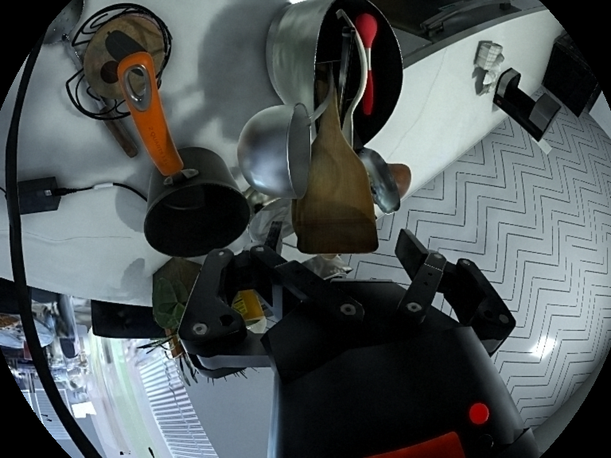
Q1. Give me the range from the camera to point (395, 174).
A1. 29.7 centimetres

Q2. Relative to where the hand is now, is the small wire stand seen at (161, 25) left or right?
A2. left

Q3. Give the vertical distance between the gripper's pointing direction and the small wire stand seen at (161, 25) in the hand-mounted camera view.
A3. up 18.9 centimetres

Q4. What planar nudge makes the fingers point straight at the wooden spatula seen at (342, 192)?
A4. right 0.3 centimetres, up 2.5 centimetres

